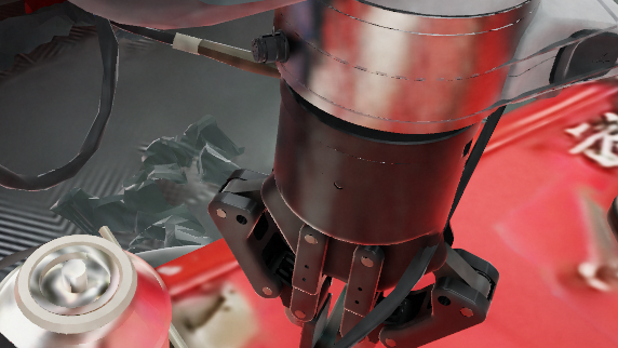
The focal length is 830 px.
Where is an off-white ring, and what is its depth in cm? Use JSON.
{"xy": [86, 321], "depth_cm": 27.1}
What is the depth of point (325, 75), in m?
0.27
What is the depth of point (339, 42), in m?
0.26
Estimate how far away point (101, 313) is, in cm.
27.4
